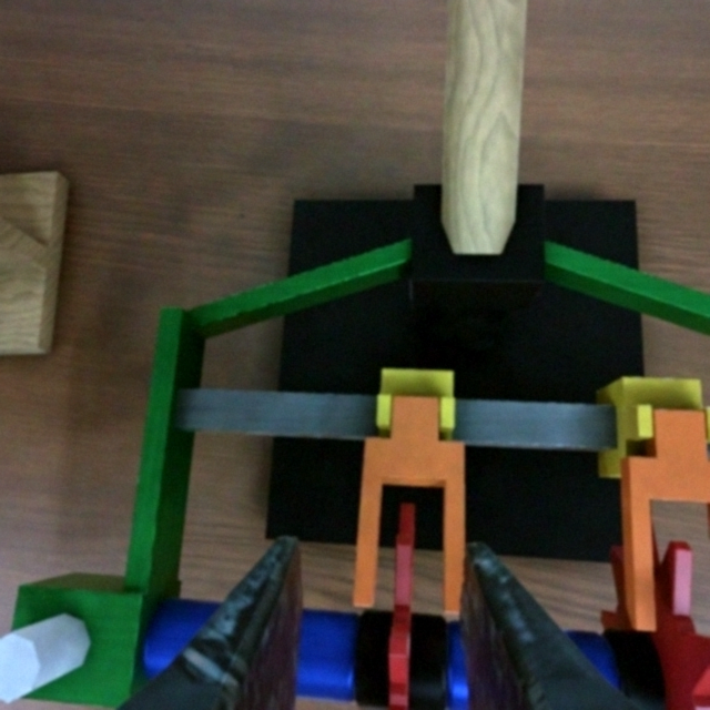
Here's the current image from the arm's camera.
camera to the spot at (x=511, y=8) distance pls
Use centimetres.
about 16.7 cm

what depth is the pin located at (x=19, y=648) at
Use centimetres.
about 13.9 cm

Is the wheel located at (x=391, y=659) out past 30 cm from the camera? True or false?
false

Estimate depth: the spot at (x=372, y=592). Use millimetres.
about 135 mm

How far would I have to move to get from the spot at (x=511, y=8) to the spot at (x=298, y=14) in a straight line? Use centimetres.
about 23.9 cm

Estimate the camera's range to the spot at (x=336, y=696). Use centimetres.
about 15.6 cm

